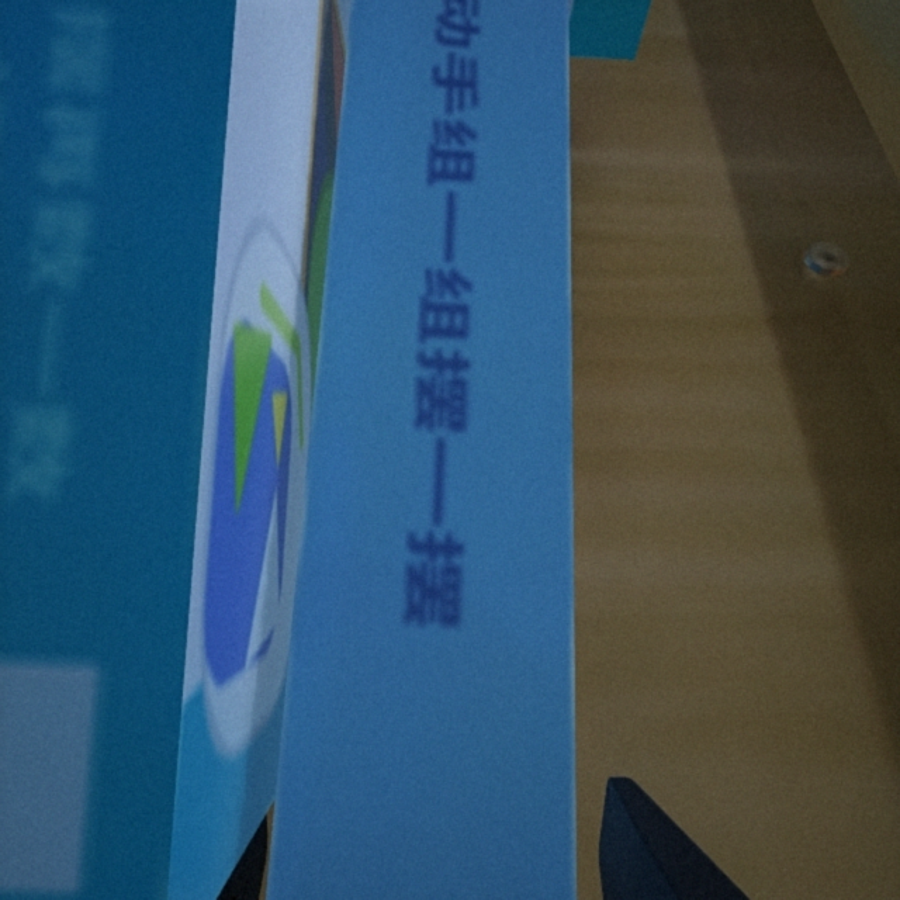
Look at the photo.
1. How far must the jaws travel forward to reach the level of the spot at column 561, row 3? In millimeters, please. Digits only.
23
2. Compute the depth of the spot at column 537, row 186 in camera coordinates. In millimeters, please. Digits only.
85
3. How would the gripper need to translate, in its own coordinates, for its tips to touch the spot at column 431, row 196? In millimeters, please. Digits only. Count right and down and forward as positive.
(0, -77, 6)
